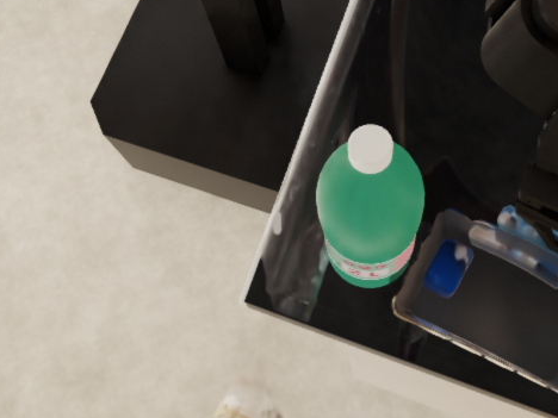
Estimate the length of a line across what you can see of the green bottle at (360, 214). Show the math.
Actual size ≈ 8.1 cm
Endpoints: (318, 214), (422, 214)
Apparent size = 422 − 318 = 104 px
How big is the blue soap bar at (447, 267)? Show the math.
Actual size ≈ 5.6 cm
Endpoints: (434, 292), (461, 243)
Apparent size = √((461 − 434)² + (292 − 243)²) = 56 px
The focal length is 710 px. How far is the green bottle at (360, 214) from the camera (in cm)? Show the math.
Depth = focal length × actual size / apparent size = 710 × 8.1 / 104 = 55.3 cm
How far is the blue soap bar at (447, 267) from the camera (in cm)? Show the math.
Depth = focal length × actual size / apparent size = 710 × 5.6 / 56 = 71.0 cm
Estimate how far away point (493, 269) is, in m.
0.725
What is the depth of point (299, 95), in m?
1.507
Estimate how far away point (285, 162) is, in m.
1.465
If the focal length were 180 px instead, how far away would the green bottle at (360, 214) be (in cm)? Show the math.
Depth = focal length × actual size / apparent size = 180 × 8.1 / 104 = 14.0 cm
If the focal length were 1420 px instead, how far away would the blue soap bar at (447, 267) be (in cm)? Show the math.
Depth = focal length × actual size / apparent size = 1420 × 5.6 / 56 = 142.0 cm
